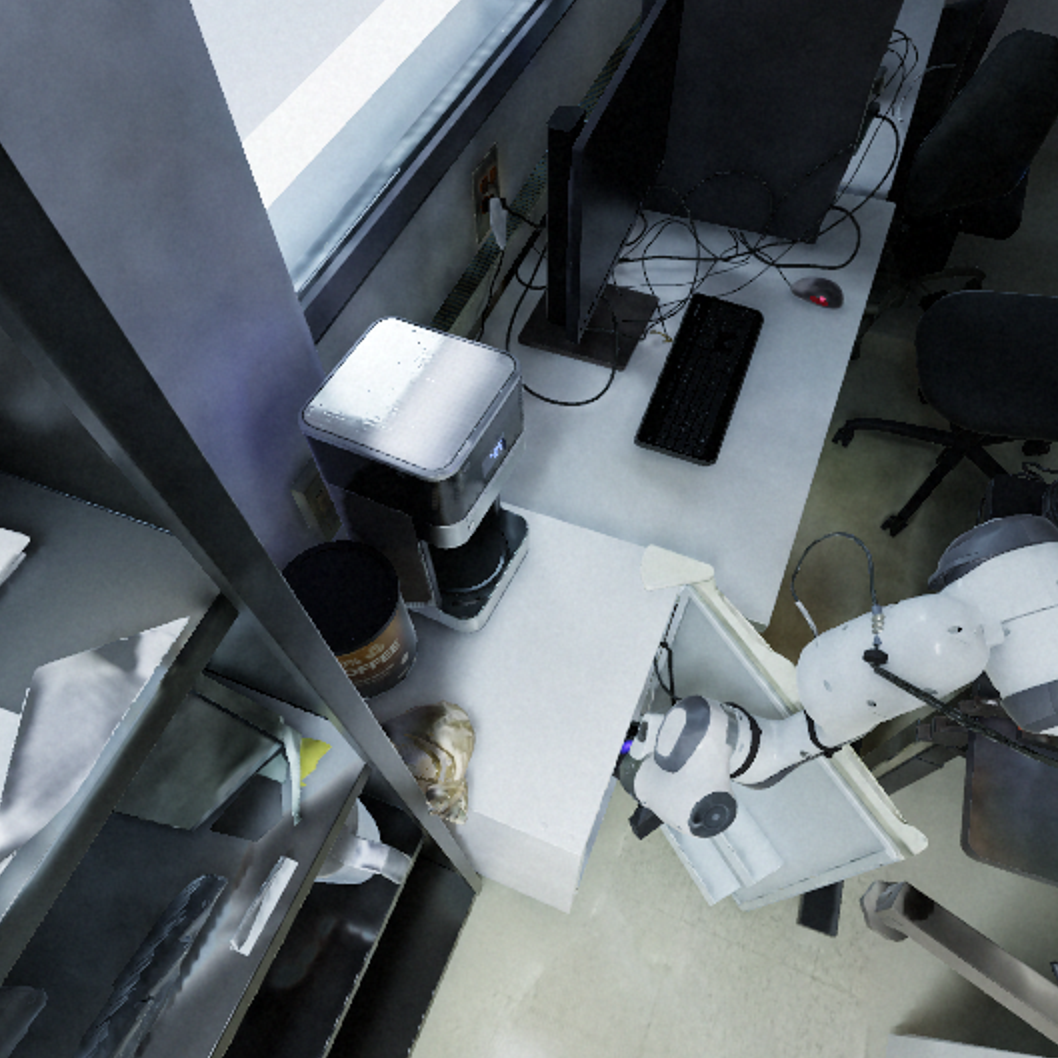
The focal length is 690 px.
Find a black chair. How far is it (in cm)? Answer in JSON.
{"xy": [985, 377], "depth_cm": 170.4}
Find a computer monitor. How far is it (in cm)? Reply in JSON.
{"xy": [621, 145], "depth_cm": 112.8}
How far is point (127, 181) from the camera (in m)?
0.57
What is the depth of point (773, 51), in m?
1.34
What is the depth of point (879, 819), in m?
0.90
